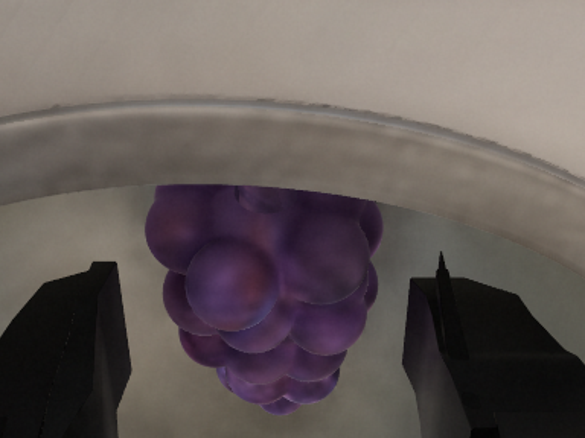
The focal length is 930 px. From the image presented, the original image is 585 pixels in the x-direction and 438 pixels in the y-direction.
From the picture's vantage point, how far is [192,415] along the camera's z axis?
21.5 cm

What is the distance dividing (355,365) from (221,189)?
0.237 ft

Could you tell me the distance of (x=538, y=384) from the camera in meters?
0.117

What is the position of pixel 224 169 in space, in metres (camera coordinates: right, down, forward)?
(-0.007, -0.005, 0.097)

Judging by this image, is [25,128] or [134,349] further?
[134,349]

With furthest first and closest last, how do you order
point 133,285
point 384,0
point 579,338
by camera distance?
point 133,285
point 579,338
point 384,0

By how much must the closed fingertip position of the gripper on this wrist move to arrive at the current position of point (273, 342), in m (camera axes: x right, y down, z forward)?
(0.001, 0.007, 0.006)

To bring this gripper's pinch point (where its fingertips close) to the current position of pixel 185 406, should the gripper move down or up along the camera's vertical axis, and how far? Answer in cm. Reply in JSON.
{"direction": "down", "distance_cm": 3.0}

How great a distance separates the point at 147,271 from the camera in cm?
19.9

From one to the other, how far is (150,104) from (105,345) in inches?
2.18

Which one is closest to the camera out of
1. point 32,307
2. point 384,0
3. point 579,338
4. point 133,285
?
point 384,0

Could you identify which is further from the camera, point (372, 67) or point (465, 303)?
point (465, 303)

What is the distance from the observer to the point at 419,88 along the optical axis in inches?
3.60

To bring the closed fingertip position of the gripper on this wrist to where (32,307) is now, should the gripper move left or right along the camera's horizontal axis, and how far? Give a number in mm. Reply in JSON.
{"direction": "left", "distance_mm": 33}

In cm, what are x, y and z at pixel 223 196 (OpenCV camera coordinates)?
(-1.2, -0.4, 15.4)

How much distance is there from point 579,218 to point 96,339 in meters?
0.066

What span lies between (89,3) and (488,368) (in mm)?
68

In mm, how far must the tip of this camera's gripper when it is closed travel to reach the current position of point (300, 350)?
21

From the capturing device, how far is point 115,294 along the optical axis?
0.462 feet

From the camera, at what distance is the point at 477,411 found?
114mm

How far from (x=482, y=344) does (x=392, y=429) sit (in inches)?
3.47

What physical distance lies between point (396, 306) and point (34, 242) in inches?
3.04

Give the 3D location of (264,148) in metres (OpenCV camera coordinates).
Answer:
(-0.003, -0.007, 0.095)

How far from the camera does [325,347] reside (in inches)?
6.31

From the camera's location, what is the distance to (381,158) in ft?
0.314

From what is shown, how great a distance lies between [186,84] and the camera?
91mm
